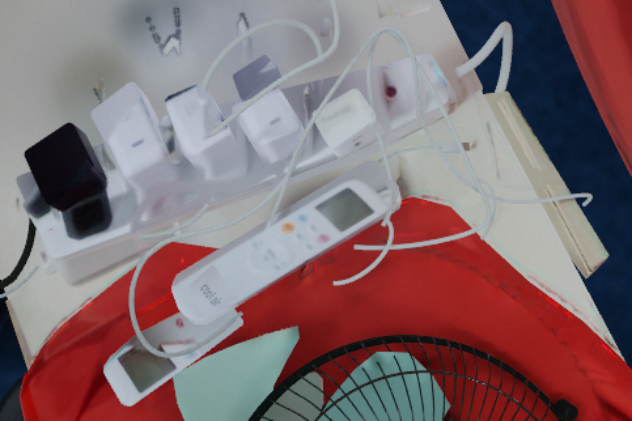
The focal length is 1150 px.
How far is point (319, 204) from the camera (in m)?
0.805
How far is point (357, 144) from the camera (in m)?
0.815
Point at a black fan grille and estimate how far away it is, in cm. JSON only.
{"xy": [563, 407], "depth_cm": 80.0}
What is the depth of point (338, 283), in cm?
81.2
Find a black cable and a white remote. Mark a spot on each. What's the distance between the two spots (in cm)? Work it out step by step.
Black cable: pixel (26, 250), depth ≈ 83.8 cm
White remote: pixel (339, 202), depth ≈ 80.7 cm
Gap in the image plane ≈ 23.3 cm
Depth gap = 83.8 - 80.7 = 3.1 cm
Total distance = √(gap in the image plane² + depth gap²) = √(23.3² + 3.1²) = 23.5 cm
